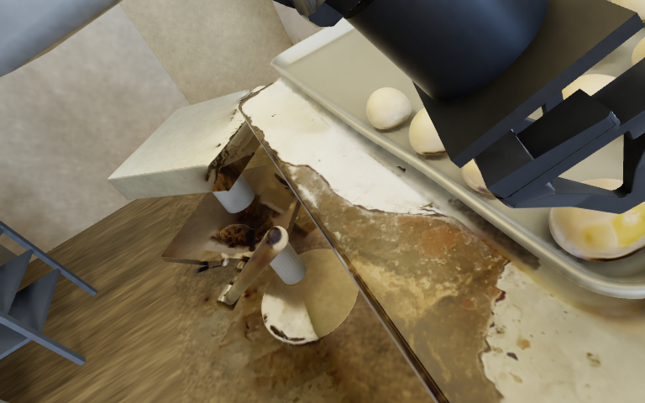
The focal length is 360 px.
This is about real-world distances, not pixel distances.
From pixel (527, 64) to pixel (490, 52) it is 13 millimeters.
From pixel (500, 7) to pixel (521, 33) it is 13 millimeters.
From pixel (259, 191) to pixel (492, 83) it is 1250 millimeters.
The range from the camera to pixel (500, 7) is 124 millimeters.
Relative to pixel (490, 52), pixel (259, 191) is further back by 1220 millimeters.
